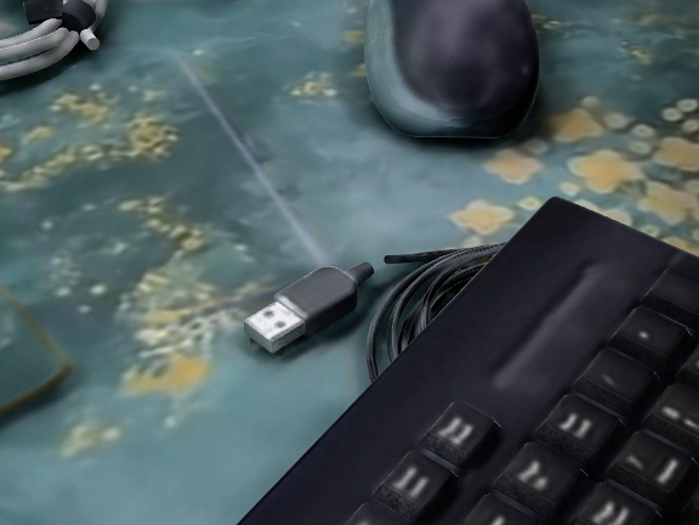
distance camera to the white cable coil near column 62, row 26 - 19.2 inches
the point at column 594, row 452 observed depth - 12.3 inches
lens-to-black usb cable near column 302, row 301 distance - 15.0 inches
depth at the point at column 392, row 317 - 14.8 inches
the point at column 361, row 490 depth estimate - 12.0 inches
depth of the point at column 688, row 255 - 14.5 inches
